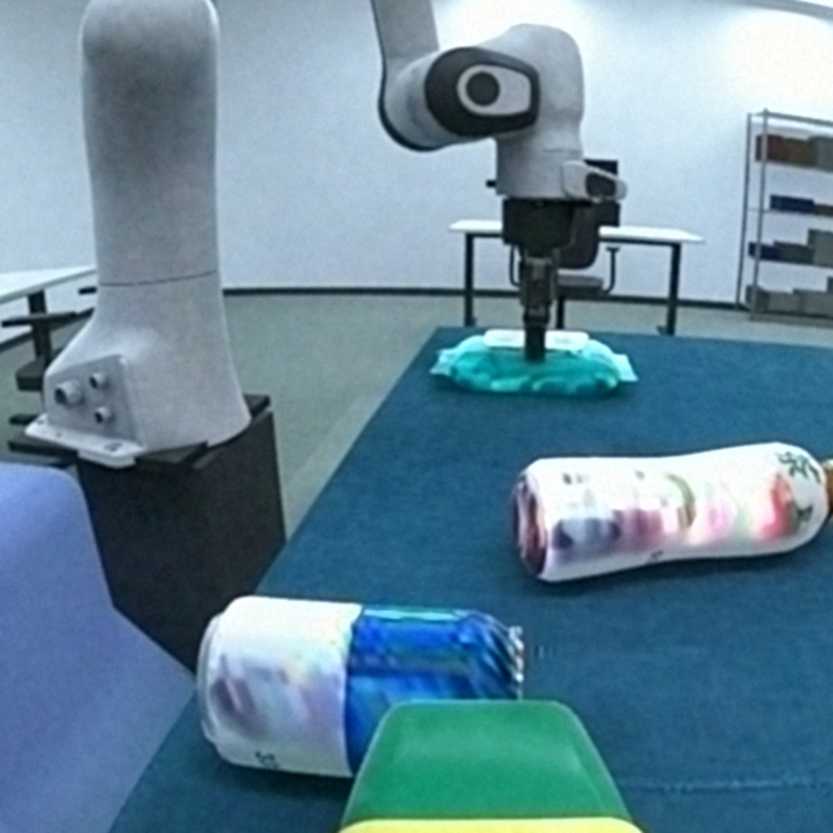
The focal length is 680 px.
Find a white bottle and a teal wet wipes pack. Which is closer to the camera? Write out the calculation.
White bottle: pixel (593, 500), depth ~ 34.2 cm
Teal wet wipes pack: pixel (556, 374), depth ~ 67.1 cm
Depths: 34.2 < 67.1
Answer: white bottle
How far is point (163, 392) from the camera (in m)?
0.51
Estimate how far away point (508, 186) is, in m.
0.62
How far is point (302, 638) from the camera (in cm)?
22.0
